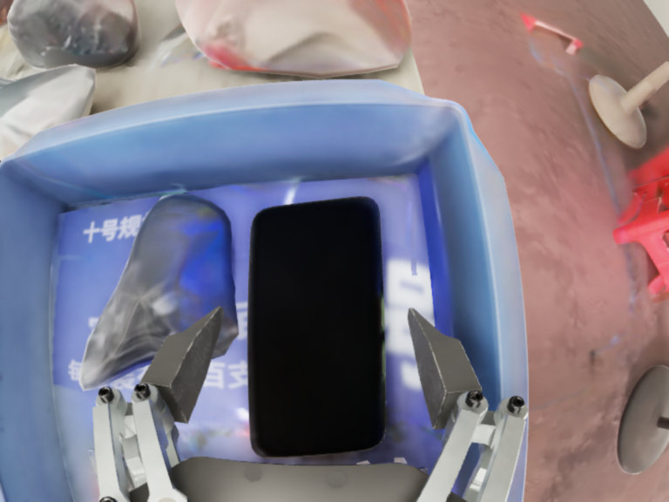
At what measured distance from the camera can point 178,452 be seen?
0.087 m

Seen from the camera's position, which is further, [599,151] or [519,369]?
[599,151]

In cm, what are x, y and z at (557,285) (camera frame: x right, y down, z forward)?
(68.6, 10.6, 86.7)

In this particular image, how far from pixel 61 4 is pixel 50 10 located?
0.018 meters

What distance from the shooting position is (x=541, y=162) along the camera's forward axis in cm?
95.5

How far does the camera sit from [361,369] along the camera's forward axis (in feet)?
0.579

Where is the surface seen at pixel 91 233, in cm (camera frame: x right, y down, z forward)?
(-16.7, -1.2, 18.8)

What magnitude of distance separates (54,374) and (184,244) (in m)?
0.143

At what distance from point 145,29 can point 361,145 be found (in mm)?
266

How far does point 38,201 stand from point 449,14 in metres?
1.491

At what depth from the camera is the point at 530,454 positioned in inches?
29.64

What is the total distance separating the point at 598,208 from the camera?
935mm

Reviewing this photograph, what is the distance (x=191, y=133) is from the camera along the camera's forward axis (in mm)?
144

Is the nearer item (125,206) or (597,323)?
(125,206)

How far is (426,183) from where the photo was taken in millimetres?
186

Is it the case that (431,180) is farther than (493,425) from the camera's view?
Yes

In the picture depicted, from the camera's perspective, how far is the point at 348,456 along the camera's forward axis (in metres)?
0.175

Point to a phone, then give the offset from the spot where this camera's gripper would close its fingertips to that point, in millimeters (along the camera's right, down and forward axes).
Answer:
(311,288), offset (-4, -4, 27)
